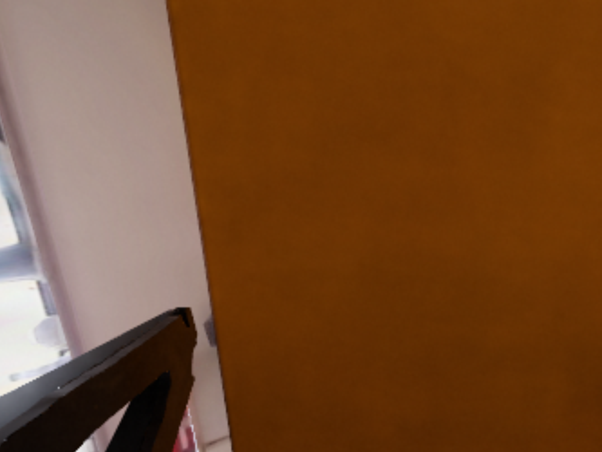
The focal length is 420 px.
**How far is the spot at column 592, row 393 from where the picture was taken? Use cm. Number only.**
6.4

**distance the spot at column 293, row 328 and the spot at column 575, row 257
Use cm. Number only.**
4.4

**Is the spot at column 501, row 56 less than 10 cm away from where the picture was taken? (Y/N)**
Y

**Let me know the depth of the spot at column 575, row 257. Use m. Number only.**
0.056

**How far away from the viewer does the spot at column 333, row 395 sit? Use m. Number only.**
0.070

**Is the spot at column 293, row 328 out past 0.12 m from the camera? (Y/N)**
N

